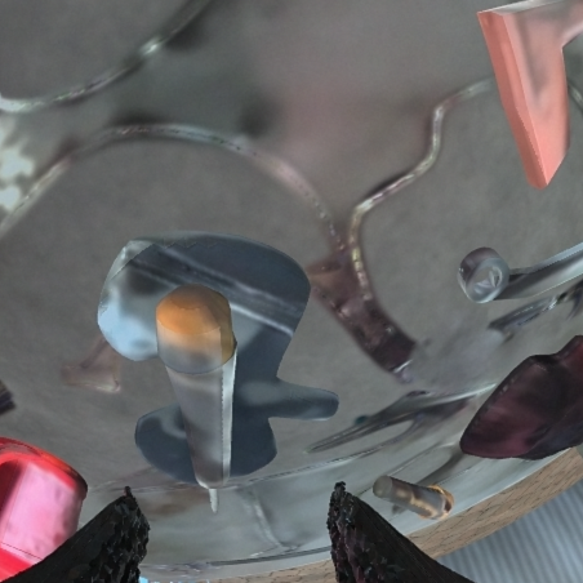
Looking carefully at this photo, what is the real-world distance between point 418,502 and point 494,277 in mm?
196

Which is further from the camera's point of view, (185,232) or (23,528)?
(23,528)

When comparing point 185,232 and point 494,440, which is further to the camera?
point 494,440

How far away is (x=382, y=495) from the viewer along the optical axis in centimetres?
23.3

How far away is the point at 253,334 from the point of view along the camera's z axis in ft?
0.441

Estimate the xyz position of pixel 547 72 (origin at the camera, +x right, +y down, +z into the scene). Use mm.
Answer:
(96, -73, 95)

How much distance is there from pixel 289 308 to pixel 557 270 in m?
0.128

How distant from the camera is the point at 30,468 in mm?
169

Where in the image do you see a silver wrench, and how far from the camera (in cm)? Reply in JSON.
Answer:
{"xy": [532, 285], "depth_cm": 14.7}

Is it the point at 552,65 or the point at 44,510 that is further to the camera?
the point at 44,510

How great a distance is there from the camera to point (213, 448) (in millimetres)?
150

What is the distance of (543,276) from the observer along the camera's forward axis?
0.145 meters

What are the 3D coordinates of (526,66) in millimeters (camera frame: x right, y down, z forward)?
(84, -72, 93)

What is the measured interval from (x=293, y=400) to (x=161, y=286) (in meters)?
0.080

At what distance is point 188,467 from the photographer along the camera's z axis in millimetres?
181

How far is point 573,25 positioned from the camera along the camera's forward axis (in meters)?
0.085

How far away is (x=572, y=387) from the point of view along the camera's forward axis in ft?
0.654
